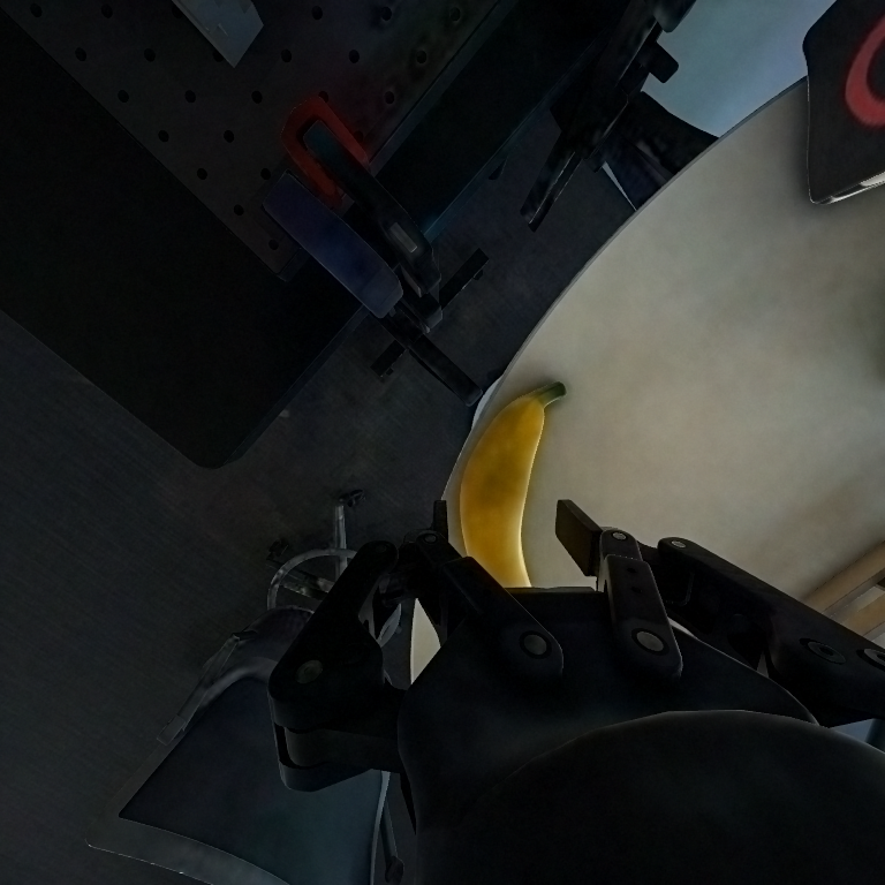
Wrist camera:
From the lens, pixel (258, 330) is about two hundred millimetres away.
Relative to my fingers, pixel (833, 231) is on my right.
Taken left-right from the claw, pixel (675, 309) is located one hundred thirteen millimetres right.
